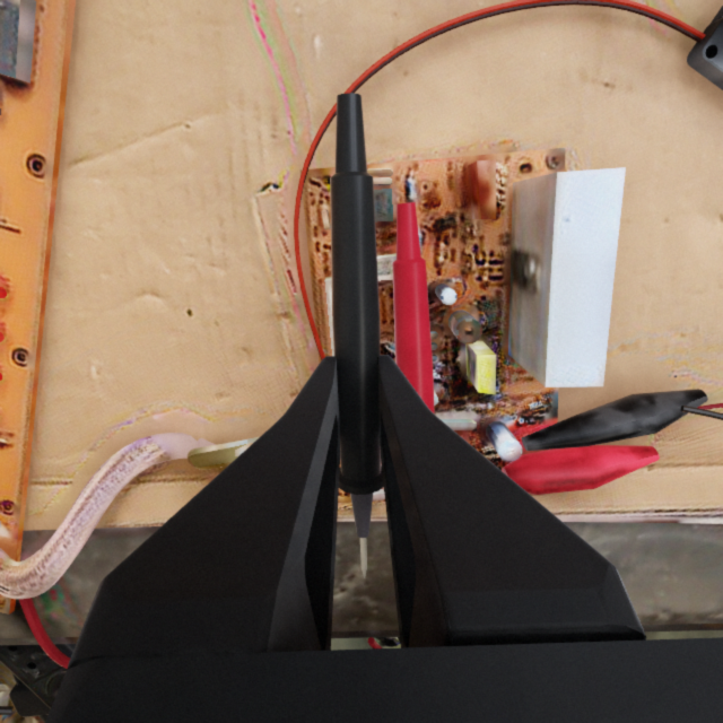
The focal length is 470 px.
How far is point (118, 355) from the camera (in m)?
0.157
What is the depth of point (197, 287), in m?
0.150
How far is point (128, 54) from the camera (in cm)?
13.0
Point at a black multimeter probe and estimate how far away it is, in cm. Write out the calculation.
Position in the image: (356, 376)
Edge pixels: (346, 92), (366, 570)
Span in pixels = sqrt((366 - 346)^2 + (570 - 92)^2) = 478 px
Real span: about 12.1 cm
Distance from the camera = focal length * real span / span in pixels = 470 * 12.1 / 478 = 11.9 cm
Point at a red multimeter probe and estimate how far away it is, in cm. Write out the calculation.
Position in the image: (408, 346)
Edge pixels: (394, 309), (429, 307)
Span in pixels = sqrt((429 - 394)^2 + (309 - 307)^2) = 35 px
Real span: about 1.0 cm
Distance from the camera = focal length * real span / span in pixels = 470 * 1.0 / 35 = 13.4 cm
